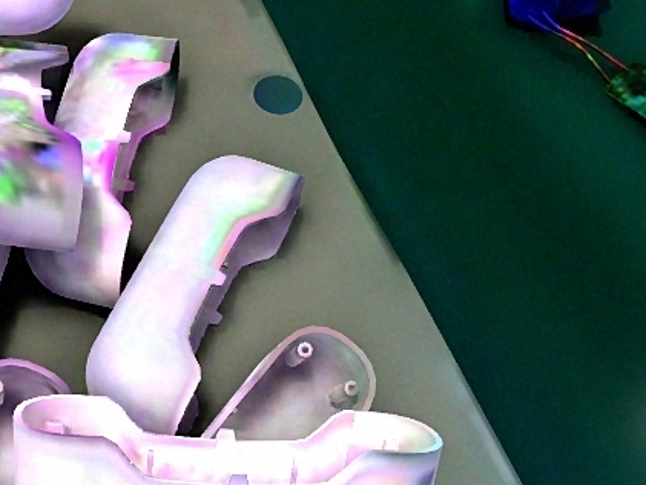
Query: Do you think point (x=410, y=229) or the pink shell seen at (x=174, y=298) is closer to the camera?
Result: pink shell seen at (x=174, y=298)
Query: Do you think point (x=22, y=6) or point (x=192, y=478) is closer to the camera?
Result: point (x=192, y=478)
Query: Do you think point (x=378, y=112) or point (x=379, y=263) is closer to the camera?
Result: point (x=379, y=263)
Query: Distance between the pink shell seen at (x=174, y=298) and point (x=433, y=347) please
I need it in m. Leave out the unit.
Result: 0.082
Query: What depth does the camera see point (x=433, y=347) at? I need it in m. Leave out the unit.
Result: 0.267
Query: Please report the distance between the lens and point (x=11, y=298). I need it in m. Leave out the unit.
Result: 0.255
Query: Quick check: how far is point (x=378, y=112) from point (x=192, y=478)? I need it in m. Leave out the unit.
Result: 0.165
